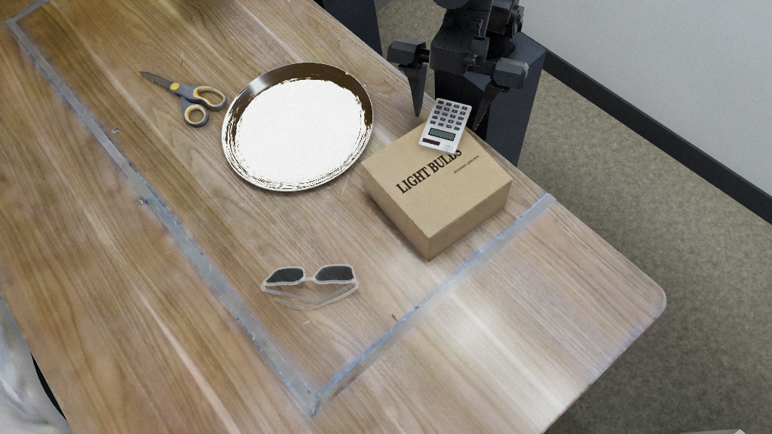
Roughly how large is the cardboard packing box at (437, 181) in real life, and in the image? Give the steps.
Actual size ≈ 17.2 cm
Opposite edges: (403, 135), (473, 229)
Apparent size = sqrt((473 - 403)^2 + (229 - 135)^2) = 117 px
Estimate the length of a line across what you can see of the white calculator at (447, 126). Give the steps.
Actual size ≈ 5.5 cm
Opposite edges: (428, 119), (462, 132)
Apparent size = sqrt((462 - 428)^2 + (132 - 119)^2) = 36 px
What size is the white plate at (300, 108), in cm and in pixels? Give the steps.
Actual size ≈ 26.0 cm
Opposite edges: (222, 126), (372, 126)
Apparent size = 372 - 222 = 150 px
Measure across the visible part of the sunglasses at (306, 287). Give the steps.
Actual size ≈ 14.5 cm
Opposite edges: (262, 290), (358, 285)
Apparent size = sqrt((358 - 262)^2 + (290 - 285)^2) = 96 px
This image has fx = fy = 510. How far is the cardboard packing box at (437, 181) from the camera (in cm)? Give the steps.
Distance = focal length * actual size / apparent size = 510 * 17.2 / 117 = 75.0 cm
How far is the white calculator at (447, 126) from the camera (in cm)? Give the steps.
Distance = focal length * actual size / apparent size = 510 * 5.5 / 36 = 77.9 cm
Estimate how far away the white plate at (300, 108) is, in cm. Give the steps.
Distance = focal length * actual size / apparent size = 510 * 26.0 / 150 = 88.4 cm
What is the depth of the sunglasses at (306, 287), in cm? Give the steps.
Distance = focal length * actual size / apparent size = 510 * 14.5 / 96 = 77.0 cm
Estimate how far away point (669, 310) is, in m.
1.516
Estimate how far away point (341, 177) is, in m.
0.822
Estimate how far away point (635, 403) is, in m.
1.420
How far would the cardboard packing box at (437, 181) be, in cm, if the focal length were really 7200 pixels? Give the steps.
Distance = focal length * actual size / apparent size = 7200 * 17.2 / 117 = 1058.5 cm
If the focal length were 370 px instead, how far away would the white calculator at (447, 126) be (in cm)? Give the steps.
Distance = focal length * actual size / apparent size = 370 * 5.5 / 36 = 56.5 cm
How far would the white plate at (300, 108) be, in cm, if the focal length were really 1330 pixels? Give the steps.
Distance = focal length * actual size / apparent size = 1330 * 26.0 / 150 = 230.5 cm
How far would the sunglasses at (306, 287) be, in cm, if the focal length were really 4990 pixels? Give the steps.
Distance = focal length * actual size / apparent size = 4990 * 14.5 / 96 = 753.7 cm
